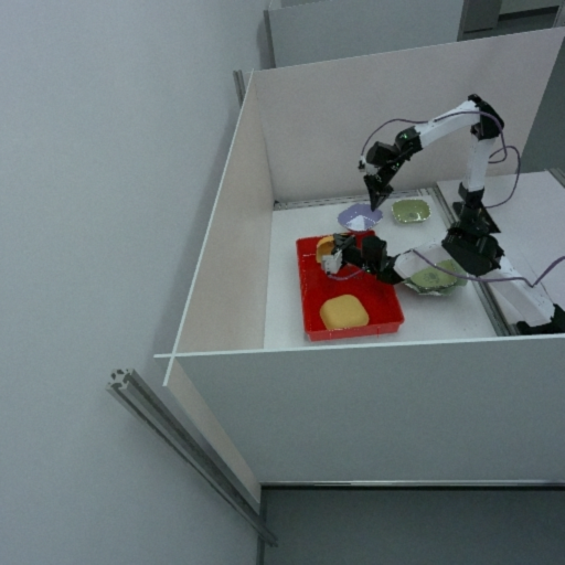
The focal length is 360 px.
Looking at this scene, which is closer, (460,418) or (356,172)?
(460,418)

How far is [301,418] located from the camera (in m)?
0.617

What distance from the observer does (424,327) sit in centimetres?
109.5

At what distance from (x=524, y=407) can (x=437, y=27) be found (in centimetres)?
232.4

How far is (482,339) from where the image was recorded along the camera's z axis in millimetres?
437

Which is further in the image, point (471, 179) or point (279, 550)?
point (279, 550)

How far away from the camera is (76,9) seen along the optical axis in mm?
509

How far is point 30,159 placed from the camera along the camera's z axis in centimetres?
40.9

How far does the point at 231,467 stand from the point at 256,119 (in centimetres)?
114.2

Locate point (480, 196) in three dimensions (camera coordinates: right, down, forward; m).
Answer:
(0.715, -0.309, 1.291)

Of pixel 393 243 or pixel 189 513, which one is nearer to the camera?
pixel 189 513

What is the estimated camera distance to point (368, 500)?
1464 millimetres

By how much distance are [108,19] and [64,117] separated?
9.74 inches

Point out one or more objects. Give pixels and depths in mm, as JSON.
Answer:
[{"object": "green dish", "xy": [405, 209], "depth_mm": 1497}, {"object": "purple dish", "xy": [354, 217], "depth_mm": 1337}]

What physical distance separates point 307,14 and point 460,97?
122.9 centimetres

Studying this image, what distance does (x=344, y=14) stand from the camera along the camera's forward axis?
2.052 meters

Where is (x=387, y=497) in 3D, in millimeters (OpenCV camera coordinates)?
(431, 878, 1462)

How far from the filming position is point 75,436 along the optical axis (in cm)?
44.9
